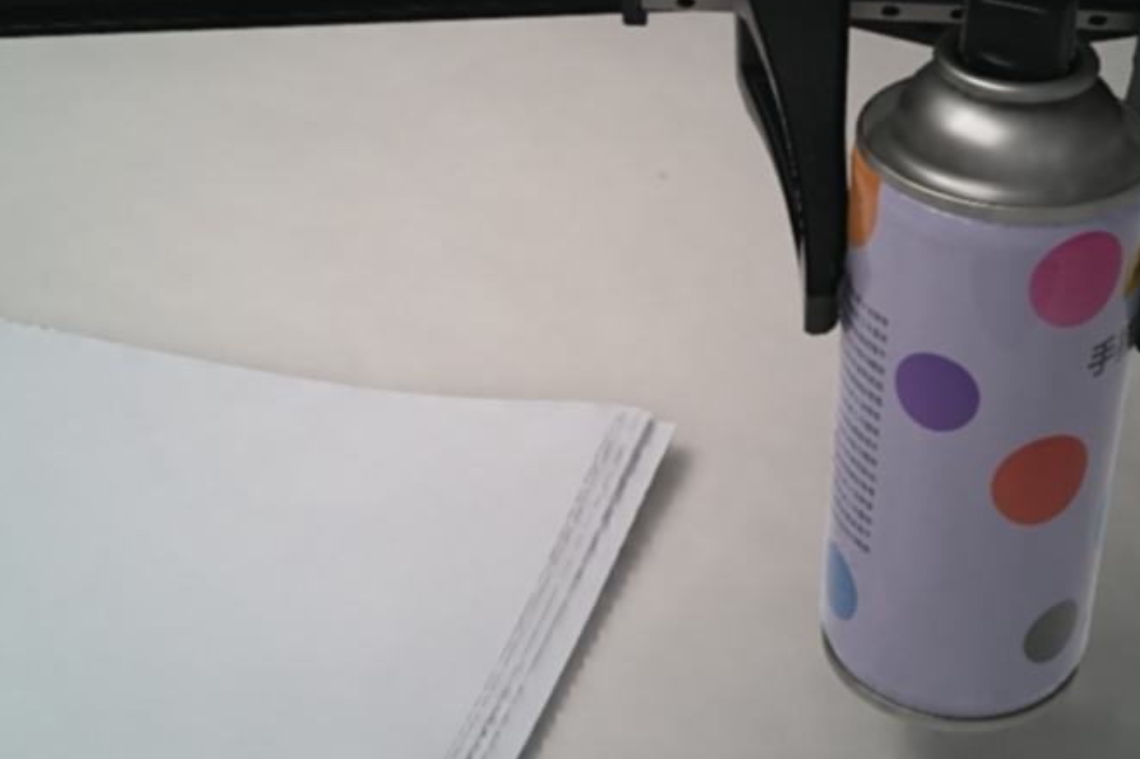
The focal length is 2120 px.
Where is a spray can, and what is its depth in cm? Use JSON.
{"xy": [986, 300], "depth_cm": 40.0}
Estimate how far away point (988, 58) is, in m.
0.399
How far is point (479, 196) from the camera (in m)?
0.745
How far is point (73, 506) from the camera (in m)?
0.580
